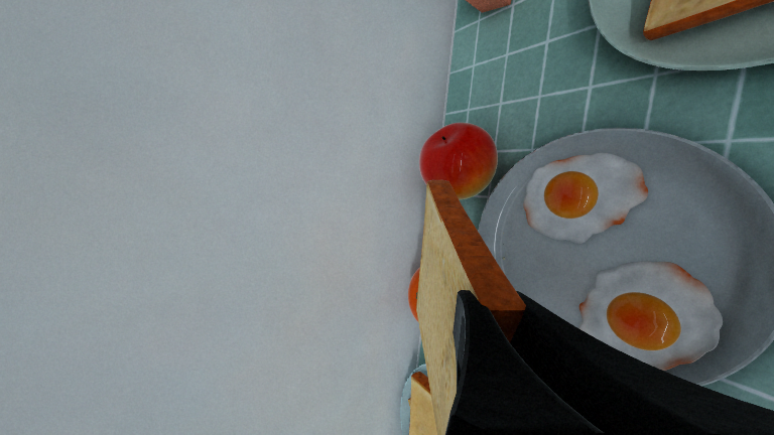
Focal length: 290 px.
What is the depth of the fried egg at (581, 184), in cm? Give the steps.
True size ≈ 6.2 cm
Opposite edges: (574, 156), (595, 233)
Size in pixels = √((595 - 574)² + (233 - 156)²) = 80 px
Depth = focal length · true size / size in pixels = 290 · 6.2 / 80 = 22.5 cm
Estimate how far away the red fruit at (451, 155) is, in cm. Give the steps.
True size ≈ 7.2 cm
Opposite edges: (424, 142), (494, 175)
Size in pixels = √((494 - 424)² + (175 - 142)²) = 77 px
Depth = focal length · true size / size in pixels = 290 · 7.2 / 77 = 27.1 cm
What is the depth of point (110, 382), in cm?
19.9
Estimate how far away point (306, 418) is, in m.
0.297
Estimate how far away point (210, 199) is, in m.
0.220
